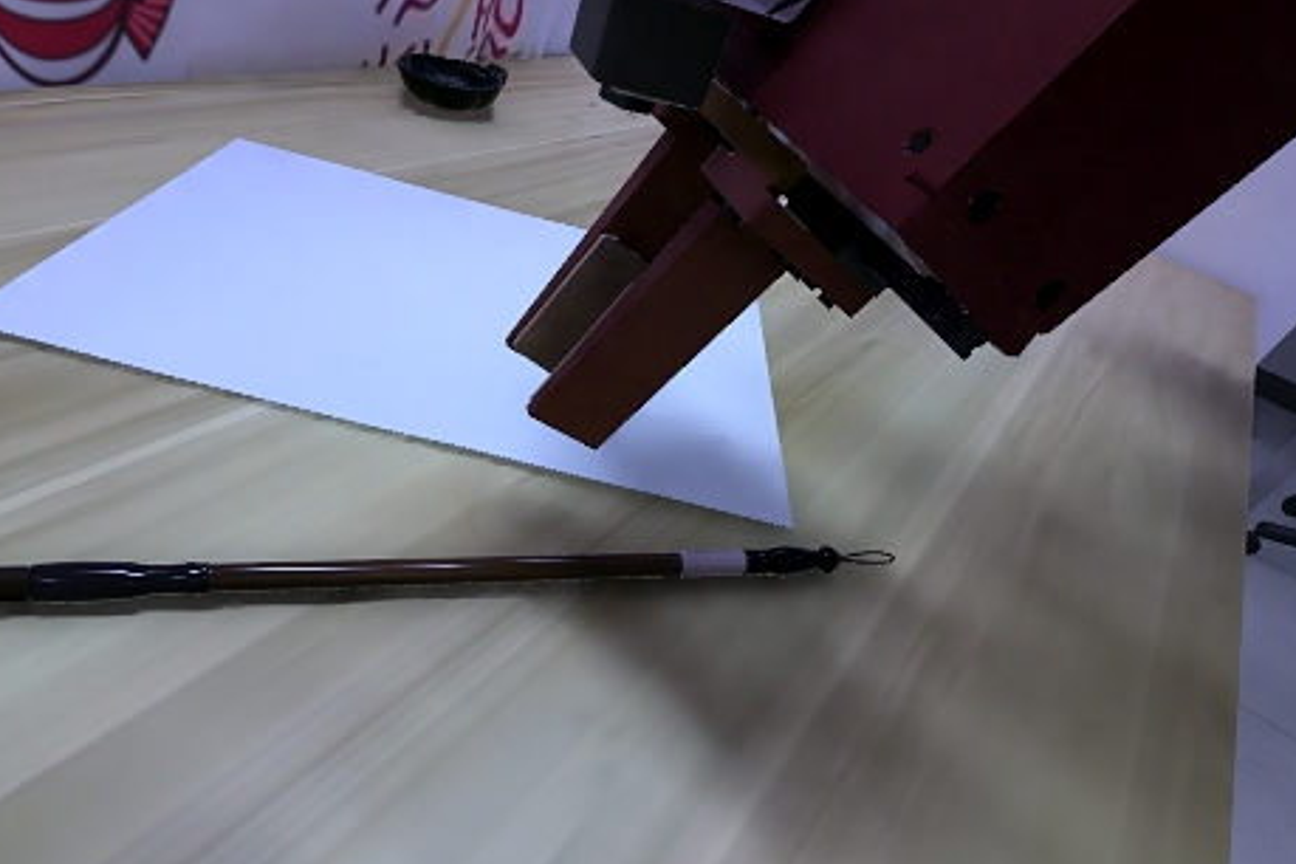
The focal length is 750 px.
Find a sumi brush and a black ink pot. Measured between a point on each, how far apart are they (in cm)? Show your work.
Sumi brush: pixel (122, 574), depth ~ 18.1 cm
Black ink pot: pixel (475, 97), depth ~ 49.4 cm
Difference in the image plane ~ 29.3 cm
Depth difference = 49.4 - 18.1 = 31.3 cm
Distance = sqrt(difference in the image plane**2 + depth difference**2) = sqrt(29.3**2 + 31.3**2) = 42.9 cm
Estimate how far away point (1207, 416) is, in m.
0.41
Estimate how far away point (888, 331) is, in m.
0.40
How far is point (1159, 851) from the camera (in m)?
0.20
